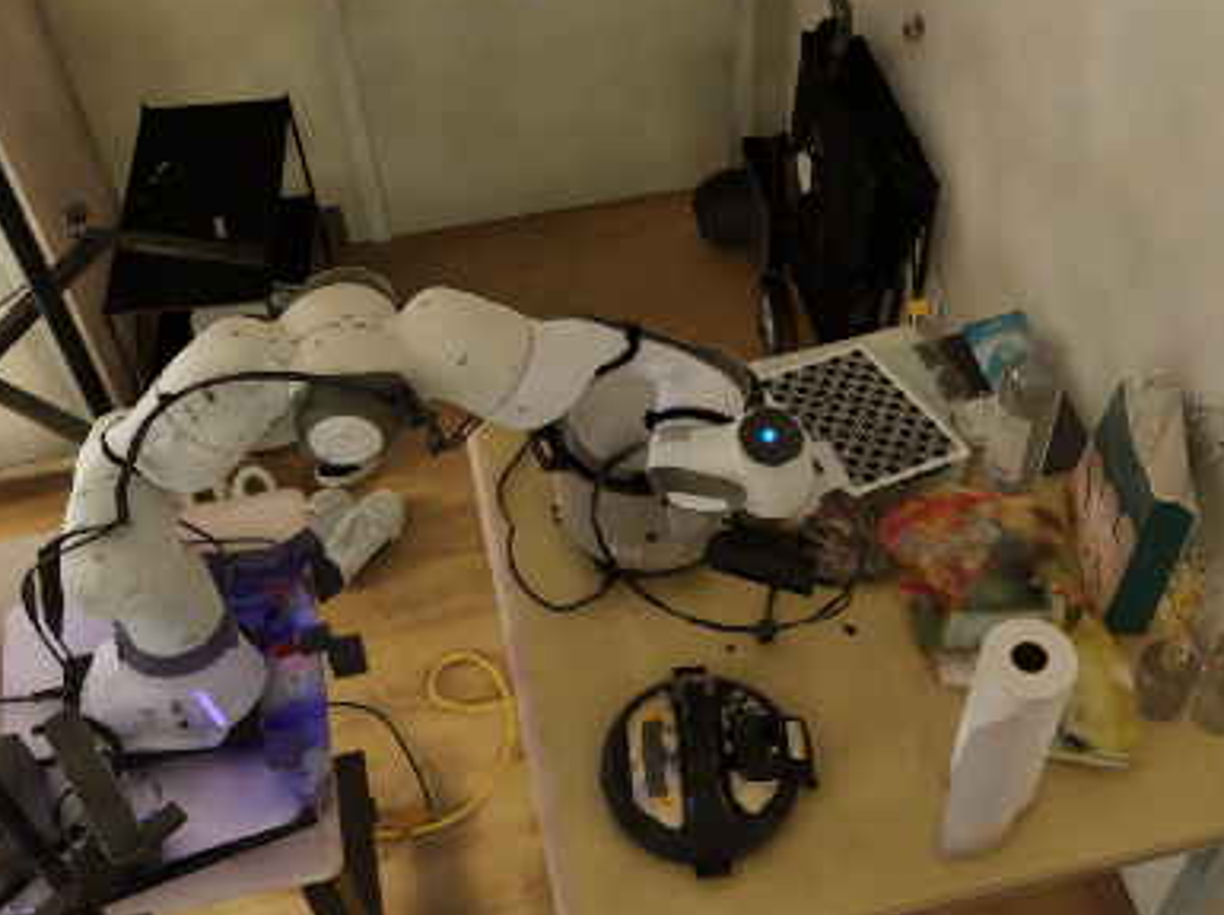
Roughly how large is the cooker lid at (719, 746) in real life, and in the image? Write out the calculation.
Real size ≈ 25.5 cm
Endpoints: (637, 848), (765, 692)
Size in pixels = √((765 − 637)² + (848 − 692)²) = 202 px
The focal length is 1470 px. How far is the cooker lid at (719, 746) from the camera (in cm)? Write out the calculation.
Depth = focal length × real size / size in pixels = 1470 × 25.5 / 202 = 185.6 cm
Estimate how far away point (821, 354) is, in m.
2.308
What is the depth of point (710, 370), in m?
1.617
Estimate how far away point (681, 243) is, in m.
3.647
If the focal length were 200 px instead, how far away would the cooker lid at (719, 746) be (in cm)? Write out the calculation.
Depth = focal length × real size / size in pixels = 200 × 25.5 / 202 = 25.2 cm
